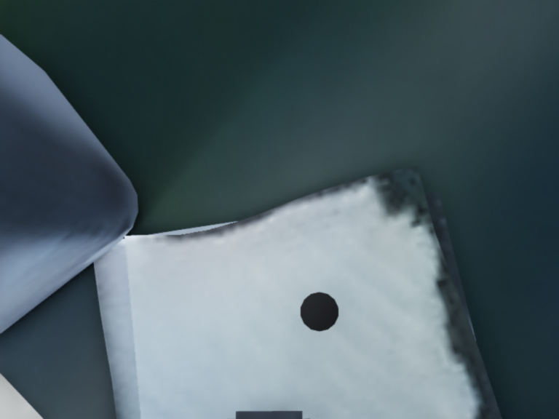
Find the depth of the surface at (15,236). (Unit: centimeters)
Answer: About 7.6 centimeters.
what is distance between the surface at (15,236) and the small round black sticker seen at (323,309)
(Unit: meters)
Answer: About 0.076 meters.
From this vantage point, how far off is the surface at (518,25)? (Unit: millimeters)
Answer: About 142 millimeters.
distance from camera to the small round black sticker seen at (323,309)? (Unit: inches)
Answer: About 5.0 inches.
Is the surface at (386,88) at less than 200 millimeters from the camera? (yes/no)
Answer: Yes.
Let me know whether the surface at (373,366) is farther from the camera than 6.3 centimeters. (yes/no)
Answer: Yes.
